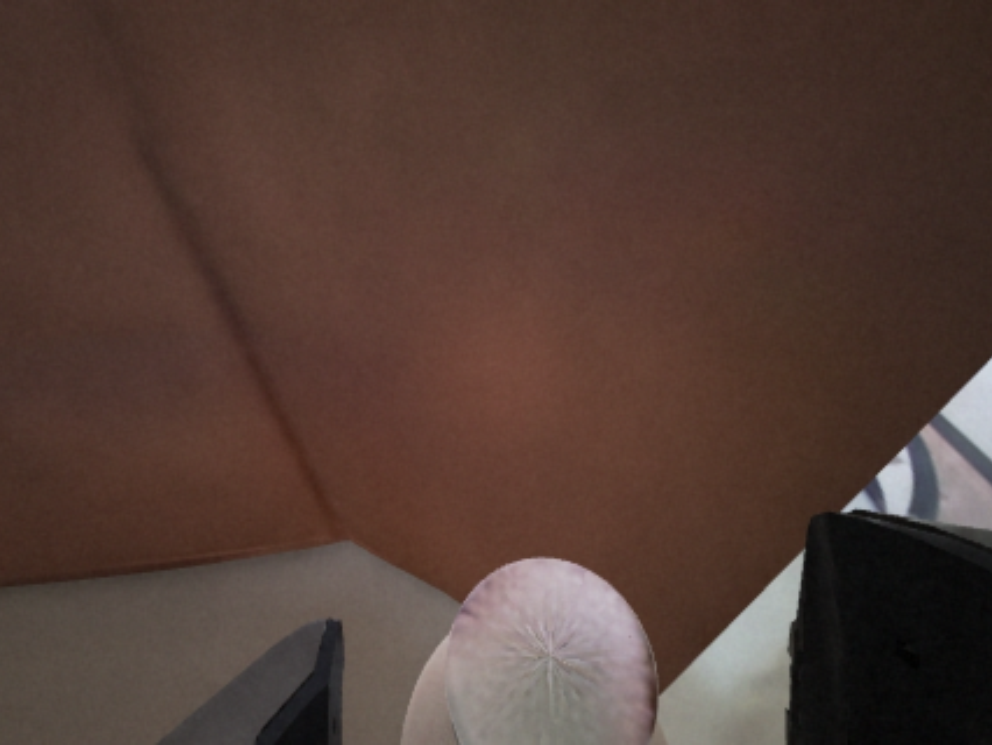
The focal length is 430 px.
[request] In the wrist camera image, does the gripper need to move up or down to point straight at pixel (541,466)?
[reply] up
[request] Would the gripper have to move left or right to meet pixel (61,403)?
[reply] left
[request] What's the image-vertical offset of pixel (61,403) from the gripper's line in the wrist camera, in centimeters? Digits only. Positive means up.
[reply] +2.8
[request] Pixel (22,564), left or right of the fingertips, and how much, in centimeters? Digits only. Count right as positive.
[reply] -31.7
